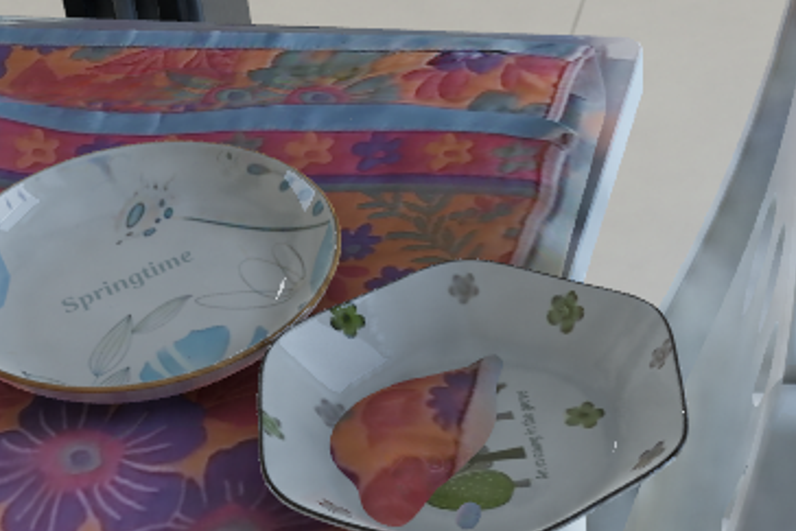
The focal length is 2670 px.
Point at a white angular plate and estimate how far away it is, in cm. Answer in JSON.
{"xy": [558, 381], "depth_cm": 124.4}
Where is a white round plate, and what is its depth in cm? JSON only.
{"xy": [62, 274], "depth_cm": 135.8}
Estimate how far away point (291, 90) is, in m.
1.47
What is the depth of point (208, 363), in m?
1.28
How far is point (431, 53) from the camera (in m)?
1.49
